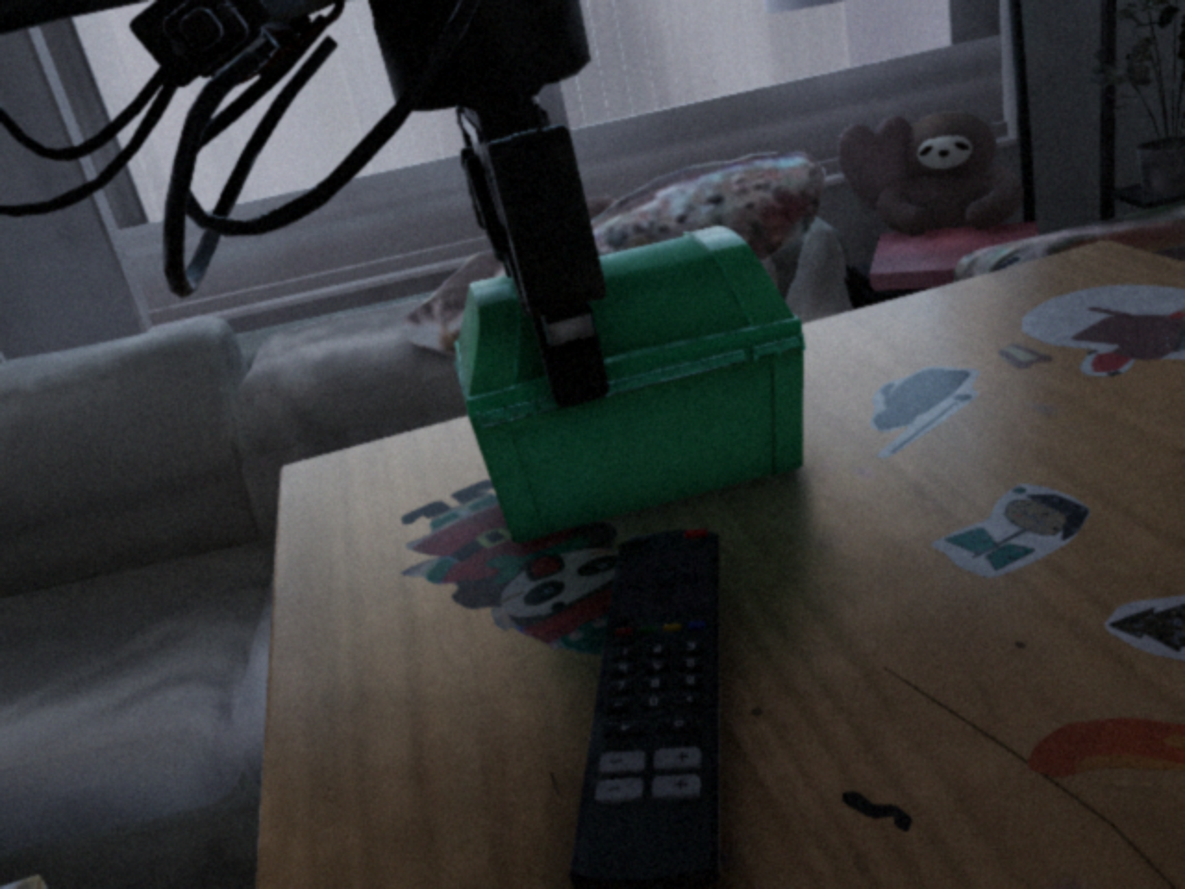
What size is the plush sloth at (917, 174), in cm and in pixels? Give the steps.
True size: about 27.4 cm
Edge pixels: (846, 182), (1007, 166)
Size in pixels = sqrt((1007 - 846)^2 + (182 - 166)^2) = 162 px
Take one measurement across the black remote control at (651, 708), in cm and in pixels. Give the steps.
True size: about 3.7 cm
Edge pixels: (594, 708), (720, 708)
Size in pixels = 720 - 594 = 126 px
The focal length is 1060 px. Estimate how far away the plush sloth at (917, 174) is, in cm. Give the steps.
Distance = focal length * true size / size in pixels = 1060 * 27.4 / 162 = 179.3 cm
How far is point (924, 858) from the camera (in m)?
0.259
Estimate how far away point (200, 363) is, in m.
1.654
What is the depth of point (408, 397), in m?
1.618
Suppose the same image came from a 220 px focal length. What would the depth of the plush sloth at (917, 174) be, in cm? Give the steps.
Distance = focal length * true size / size in pixels = 220 * 27.4 / 162 = 37.2 cm
